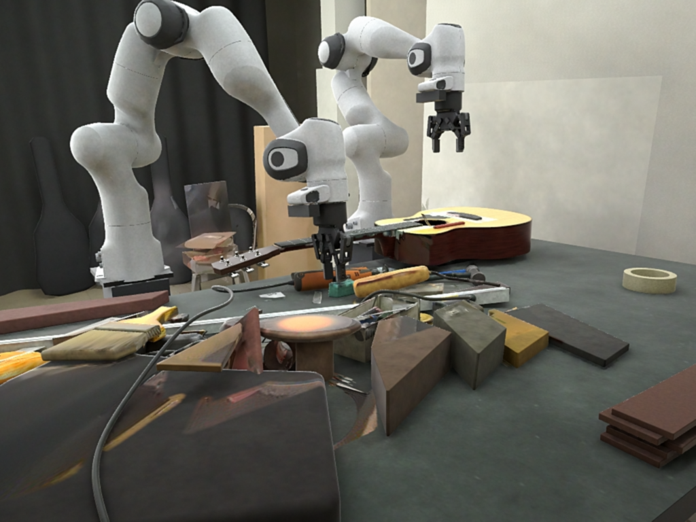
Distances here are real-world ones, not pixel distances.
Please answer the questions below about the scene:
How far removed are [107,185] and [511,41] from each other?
1.400 meters

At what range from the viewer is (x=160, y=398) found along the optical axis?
24.09 inches

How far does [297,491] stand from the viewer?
44.4cm

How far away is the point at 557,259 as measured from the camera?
147.1cm

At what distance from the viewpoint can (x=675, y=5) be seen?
54.16 inches

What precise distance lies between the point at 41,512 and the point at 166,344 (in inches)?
10.41

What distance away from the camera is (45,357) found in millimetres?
724

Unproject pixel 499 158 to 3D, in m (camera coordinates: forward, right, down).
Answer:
(1.945, 0.565, -0.385)

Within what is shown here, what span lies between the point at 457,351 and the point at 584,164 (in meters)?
1.178

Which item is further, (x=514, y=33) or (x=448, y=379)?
(x=514, y=33)

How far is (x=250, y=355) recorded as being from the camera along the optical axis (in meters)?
0.695

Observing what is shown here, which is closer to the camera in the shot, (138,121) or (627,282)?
(627,282)

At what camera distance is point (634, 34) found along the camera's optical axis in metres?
1.474

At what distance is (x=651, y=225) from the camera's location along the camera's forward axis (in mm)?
1532

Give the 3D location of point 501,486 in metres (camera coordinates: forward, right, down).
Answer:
(0.512, 0.151, 0.222)

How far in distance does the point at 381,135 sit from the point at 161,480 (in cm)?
138.7

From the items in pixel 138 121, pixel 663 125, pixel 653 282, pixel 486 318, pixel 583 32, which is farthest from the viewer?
pixel 583 32
